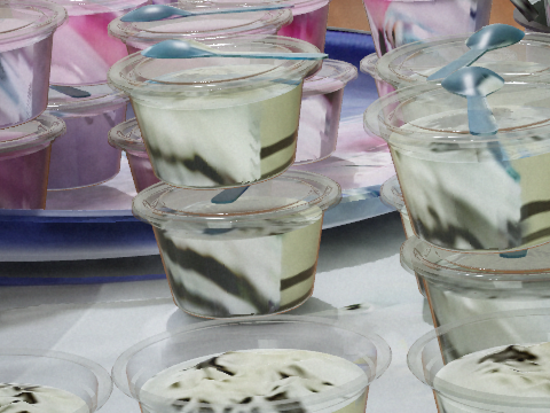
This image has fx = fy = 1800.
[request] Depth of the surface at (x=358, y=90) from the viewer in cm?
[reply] Around 108.4 cm
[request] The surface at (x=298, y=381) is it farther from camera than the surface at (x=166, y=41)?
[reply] No
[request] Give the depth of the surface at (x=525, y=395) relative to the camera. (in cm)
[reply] Around 48.3 cm
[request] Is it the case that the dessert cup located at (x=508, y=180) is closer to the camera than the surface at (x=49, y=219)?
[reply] Yes
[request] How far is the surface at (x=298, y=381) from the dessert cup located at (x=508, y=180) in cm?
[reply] Around 10.6 cm
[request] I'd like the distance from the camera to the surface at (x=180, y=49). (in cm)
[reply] Around 67.7 cm
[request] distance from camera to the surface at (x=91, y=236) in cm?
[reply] Around 73.9 cm
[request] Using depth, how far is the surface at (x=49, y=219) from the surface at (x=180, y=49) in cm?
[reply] Around 9.9 cm
